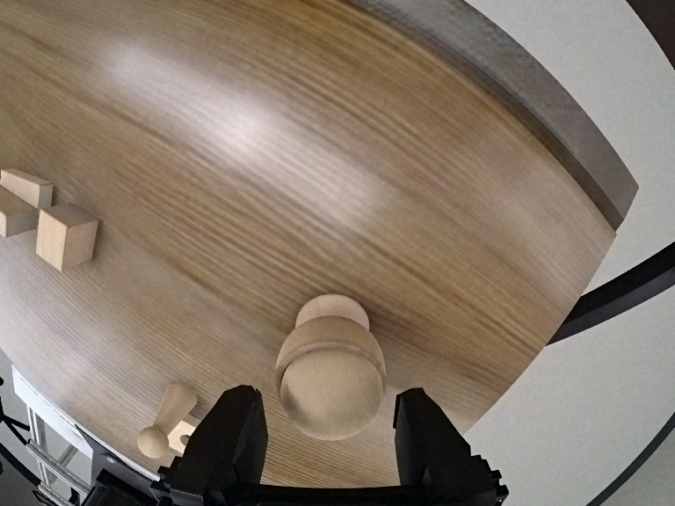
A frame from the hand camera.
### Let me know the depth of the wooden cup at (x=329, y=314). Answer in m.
~0.16 metres

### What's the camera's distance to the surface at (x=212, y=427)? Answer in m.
~0.08 metres

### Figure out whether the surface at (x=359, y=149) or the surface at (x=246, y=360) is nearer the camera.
The surface at (x=359, y=149)

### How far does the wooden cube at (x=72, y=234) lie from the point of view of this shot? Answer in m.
~0.14 metres

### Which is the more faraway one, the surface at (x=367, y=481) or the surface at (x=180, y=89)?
The surface at (x=367, y=481)

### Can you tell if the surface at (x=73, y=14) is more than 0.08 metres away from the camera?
Yep

